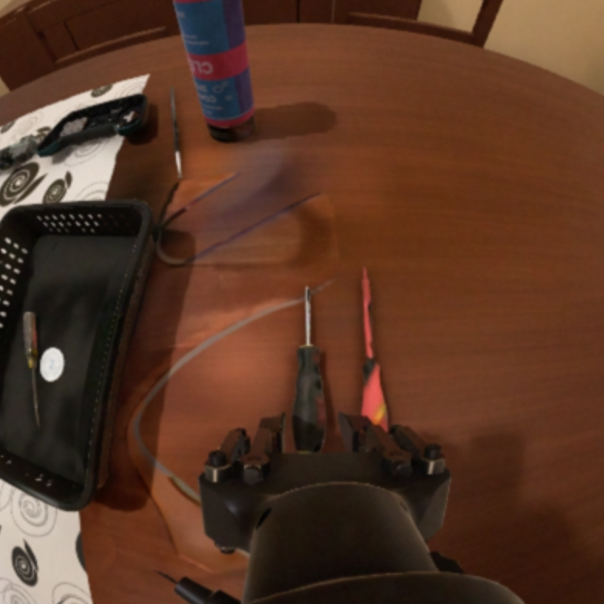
Quick one: the spot at (184, 139) or the spot at (271, 36), which is farther out from the camera? Answer in JSON. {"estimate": "spot at (271, 36)"}
What distance separates the black plastic basket at (84, 280) from the camera (cm)? Answer in JSON. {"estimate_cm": 27.6}
I want to know how far the spot at (468, 93) is from the camera. In cm, please. Answer in JSON. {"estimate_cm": 38.4}
